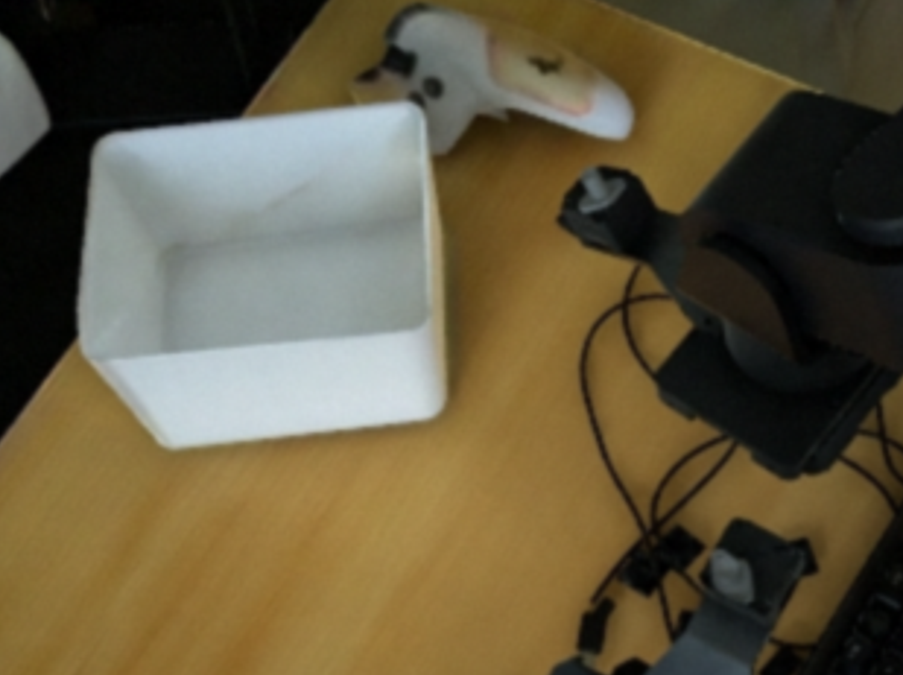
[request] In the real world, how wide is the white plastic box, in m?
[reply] 0.162
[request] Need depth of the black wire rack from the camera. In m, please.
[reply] 1.227
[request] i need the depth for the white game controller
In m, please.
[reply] 1.056
